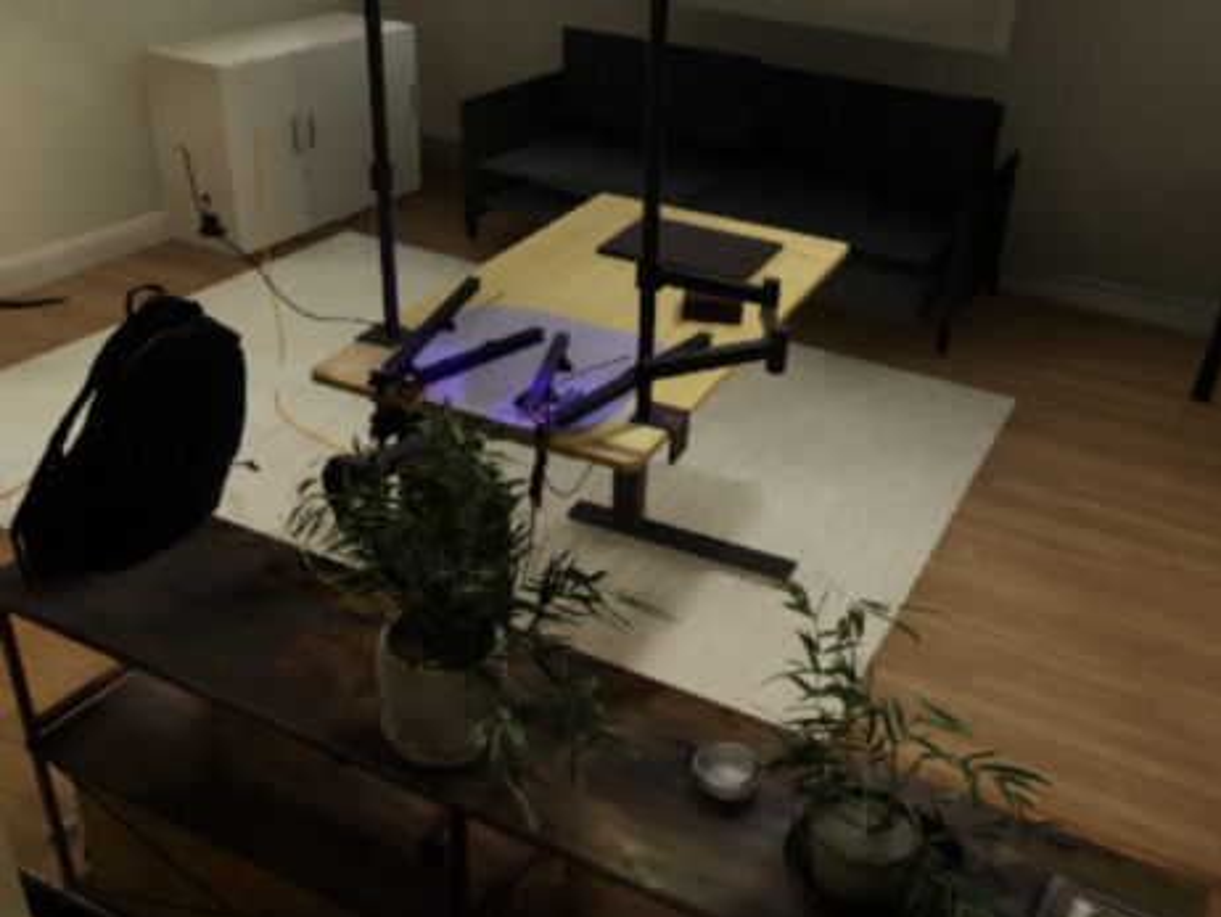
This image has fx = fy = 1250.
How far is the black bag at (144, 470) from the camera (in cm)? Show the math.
Actual span ≈ 44.6 cm
Opposite edges: (89, 573), (223, 325)
Span in the image = √((223 - 89)² + (573 - 325)²) = 282 px
Distance from the camera = focal length · actual span / span in the image = 1250 · 44.6 / 282 = 197.7 cm
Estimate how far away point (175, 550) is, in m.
2.040
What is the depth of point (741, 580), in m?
3.407
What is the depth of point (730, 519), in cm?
367.6
